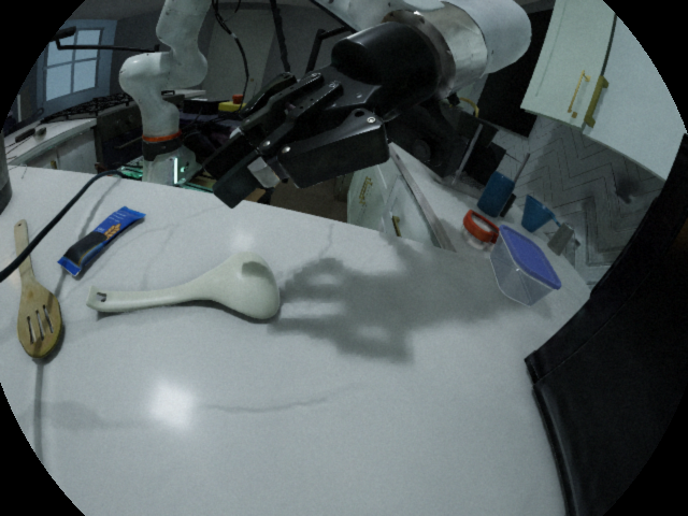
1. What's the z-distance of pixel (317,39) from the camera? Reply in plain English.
The depth is 54.5 cm.
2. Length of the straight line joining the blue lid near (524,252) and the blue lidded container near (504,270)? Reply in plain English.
Approximately 5.9 cm.
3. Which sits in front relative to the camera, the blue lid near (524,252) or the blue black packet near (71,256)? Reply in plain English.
The nearer one is the blue black packet.
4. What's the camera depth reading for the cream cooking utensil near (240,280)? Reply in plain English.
Approximately 20.1 cm.
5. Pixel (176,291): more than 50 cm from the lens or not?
No
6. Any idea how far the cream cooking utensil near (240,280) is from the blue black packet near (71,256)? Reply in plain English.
Looks like 21.6 cm.
